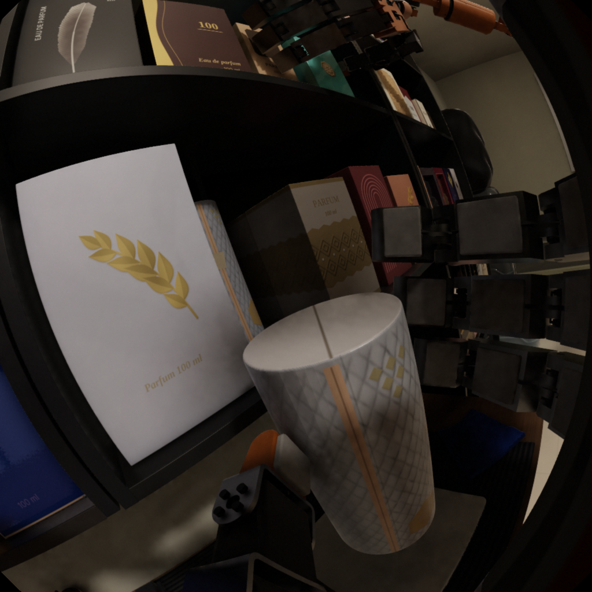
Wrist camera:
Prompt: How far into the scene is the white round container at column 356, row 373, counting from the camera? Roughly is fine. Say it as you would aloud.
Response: ten centimetres

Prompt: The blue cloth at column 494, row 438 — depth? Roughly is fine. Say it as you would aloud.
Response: thirty-seven centimetres

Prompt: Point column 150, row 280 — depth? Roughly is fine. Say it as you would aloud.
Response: seventeen centimetres

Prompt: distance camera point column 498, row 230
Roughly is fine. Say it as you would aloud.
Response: ten centimetres

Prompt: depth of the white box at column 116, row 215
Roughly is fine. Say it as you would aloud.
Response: fifteen centimetres

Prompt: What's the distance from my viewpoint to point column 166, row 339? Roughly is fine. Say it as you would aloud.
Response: seventeen centimetres

